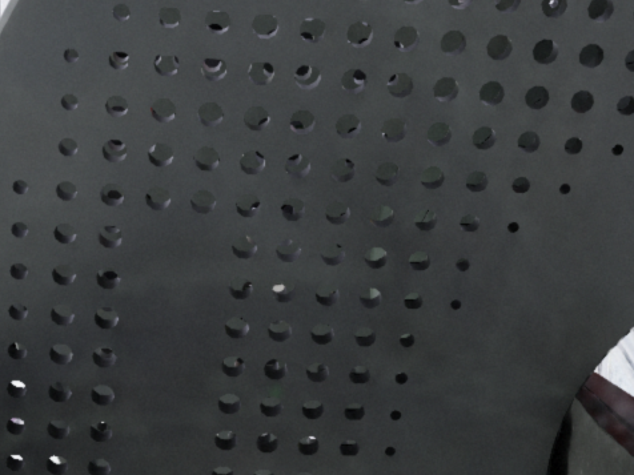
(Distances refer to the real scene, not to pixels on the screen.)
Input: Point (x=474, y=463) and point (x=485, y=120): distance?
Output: 0.040m
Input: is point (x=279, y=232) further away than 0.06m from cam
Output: yes
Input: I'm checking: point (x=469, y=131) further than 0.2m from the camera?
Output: no
